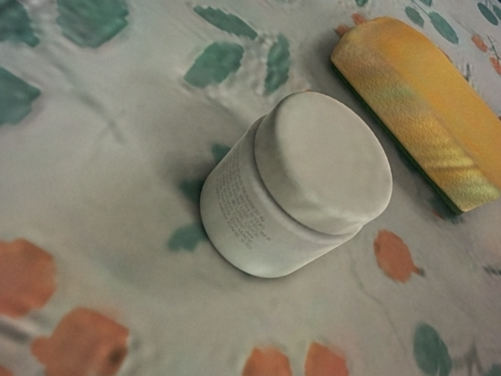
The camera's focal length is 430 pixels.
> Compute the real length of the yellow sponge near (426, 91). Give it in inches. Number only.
4.7
